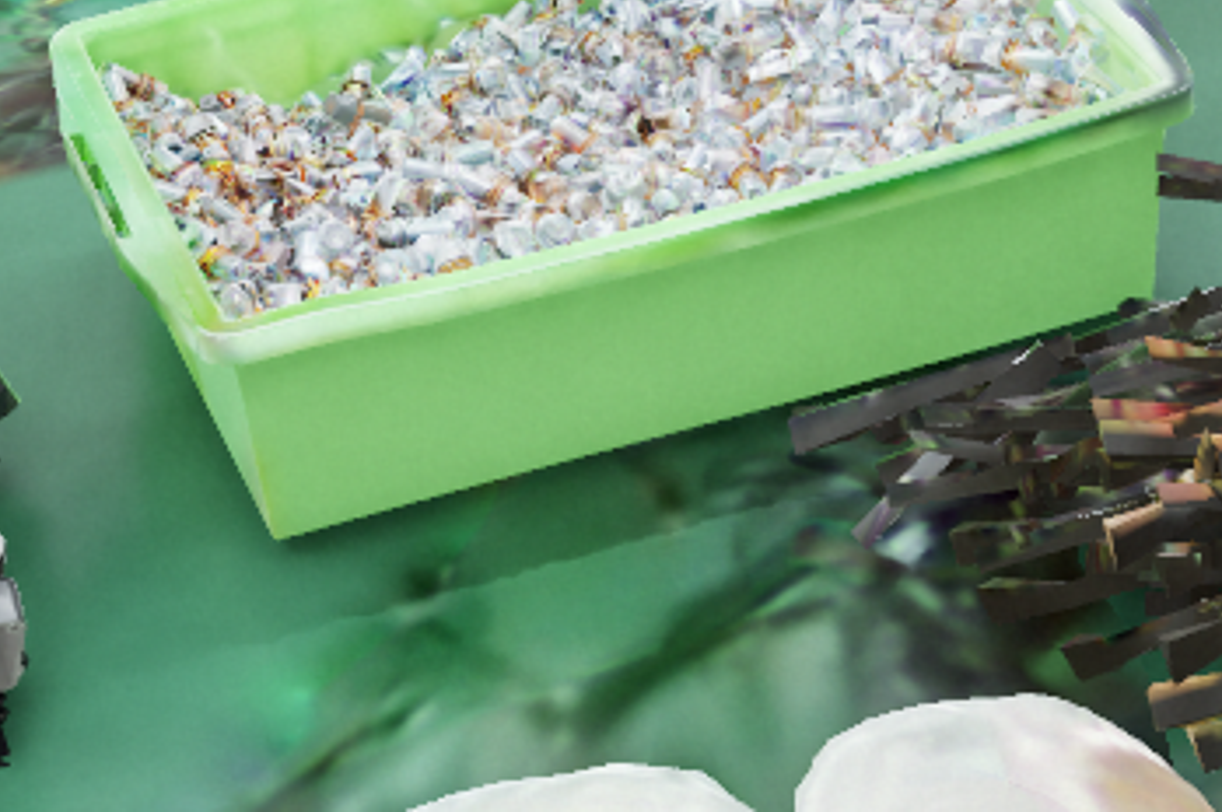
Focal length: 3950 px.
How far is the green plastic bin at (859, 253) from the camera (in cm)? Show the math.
Physical size: about 43.8 cm
Edge pixels: (140, 290), (1158, 16)
Size in pixels = sqrt((1158 - 140)^2 + (290 - 16)^2) = 1054 px
Distance from the camera = focal length * physical size / size in pixels = 3950 * 43.8 / 1054 = 164.1 cm
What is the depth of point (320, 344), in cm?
151.6
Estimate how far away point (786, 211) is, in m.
1.55
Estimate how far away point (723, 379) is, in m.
1.60
